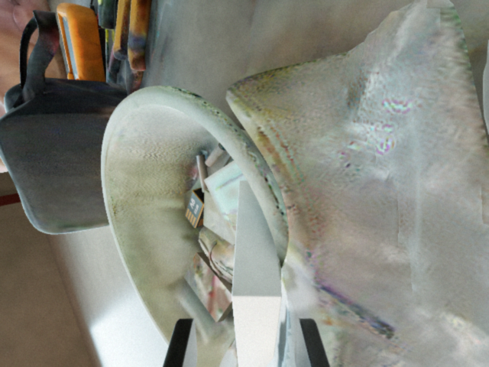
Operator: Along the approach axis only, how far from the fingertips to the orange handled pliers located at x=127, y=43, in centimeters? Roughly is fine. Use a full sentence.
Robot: In the gripper's forward direction, the gap from the tips to the orange handled pliers located at x=127, y=43 measures 30 cm.
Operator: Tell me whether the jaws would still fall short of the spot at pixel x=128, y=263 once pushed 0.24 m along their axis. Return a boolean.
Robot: False
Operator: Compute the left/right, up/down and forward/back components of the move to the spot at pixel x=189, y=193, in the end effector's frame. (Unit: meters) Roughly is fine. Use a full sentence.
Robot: The fingertips will meet the spot at pixel x=189, y=193 after a gripper-frame move of 0.07 m to the left, 0.03 m down and 0.23 m forward.
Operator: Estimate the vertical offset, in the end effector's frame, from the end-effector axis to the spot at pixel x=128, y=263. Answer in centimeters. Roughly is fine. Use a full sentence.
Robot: For the arm to point straight at the spot at pixel x=128, y=263, its up/down shift in the gripper's frame is 10 cm down.
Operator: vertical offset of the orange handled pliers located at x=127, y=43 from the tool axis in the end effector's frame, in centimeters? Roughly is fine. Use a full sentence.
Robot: For the arm to point straight at the orange handled pliers located at x=127, y=43, its up/down shift in gripper coordinates is 16 cm up.
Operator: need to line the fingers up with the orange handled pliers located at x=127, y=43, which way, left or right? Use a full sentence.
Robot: In the photo, the orange handled pliers located at x=127, y=43 is found to the left of the gripper.
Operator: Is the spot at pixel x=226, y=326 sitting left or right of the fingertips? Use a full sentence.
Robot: To grasp the spot at pixel x=226, y=326, the jaws have to slide left.
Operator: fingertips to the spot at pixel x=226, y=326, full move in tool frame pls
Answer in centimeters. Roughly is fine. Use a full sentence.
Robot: The hand-frame displacement from the fingertips to the spot at pixel x=226, y=326 is 2 cm to the left, 14 cm down and 13 cm forward.
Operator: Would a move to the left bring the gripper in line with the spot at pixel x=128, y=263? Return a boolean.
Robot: True
